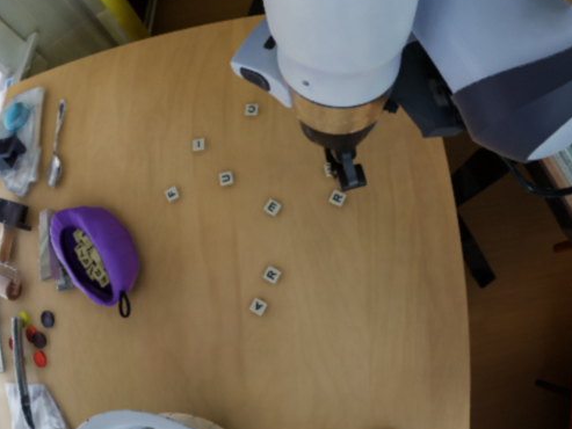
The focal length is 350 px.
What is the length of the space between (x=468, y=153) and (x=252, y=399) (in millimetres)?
1183

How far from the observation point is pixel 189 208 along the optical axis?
51.1cm

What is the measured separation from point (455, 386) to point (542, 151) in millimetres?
395

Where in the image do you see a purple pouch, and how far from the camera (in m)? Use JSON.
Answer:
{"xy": [88, 220], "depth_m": 0.481}

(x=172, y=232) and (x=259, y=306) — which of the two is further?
(x=172, y=232)

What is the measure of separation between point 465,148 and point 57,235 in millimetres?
1324

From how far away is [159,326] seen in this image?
480mm

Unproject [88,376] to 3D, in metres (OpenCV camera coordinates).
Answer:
(-0.320, 0.267, 0.474)

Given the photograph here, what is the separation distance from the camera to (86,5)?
3.181 feet

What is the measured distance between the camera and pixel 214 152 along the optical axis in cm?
52.4

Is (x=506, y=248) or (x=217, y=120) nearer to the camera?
(x=217, y=120)

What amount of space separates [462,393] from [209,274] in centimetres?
40.2

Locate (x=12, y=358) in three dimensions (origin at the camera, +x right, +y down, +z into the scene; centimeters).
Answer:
(-51.9, 28.1, 49.4)

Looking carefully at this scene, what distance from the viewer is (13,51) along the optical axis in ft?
2.165

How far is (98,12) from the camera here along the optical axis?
1046 mm

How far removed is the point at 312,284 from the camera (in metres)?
0.470

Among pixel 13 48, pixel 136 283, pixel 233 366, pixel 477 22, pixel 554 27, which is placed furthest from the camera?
pixel 13 48

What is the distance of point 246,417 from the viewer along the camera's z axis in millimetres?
441
